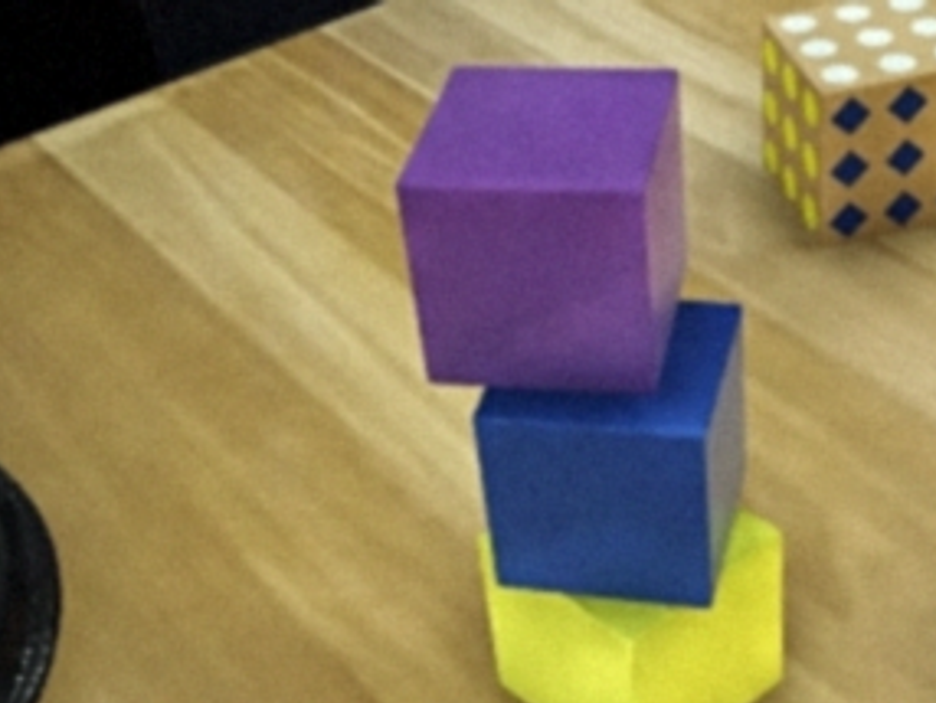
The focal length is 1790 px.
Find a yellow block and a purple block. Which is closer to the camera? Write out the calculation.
Yellow block: pixel (574, 649), depth ≈ 20.9 cm
Purple block: pixel (577, 174), depth ≈ 17.7 cm
Compare the depths: 17.7 < 20.9
Closer: purple block
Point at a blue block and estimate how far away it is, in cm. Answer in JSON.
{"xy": [643, 518], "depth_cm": 19.4}
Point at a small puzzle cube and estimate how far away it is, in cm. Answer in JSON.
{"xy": [901, 76], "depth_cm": 28.5}
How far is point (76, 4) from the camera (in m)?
0.508
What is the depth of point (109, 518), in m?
0.262
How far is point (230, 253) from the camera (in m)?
0.316
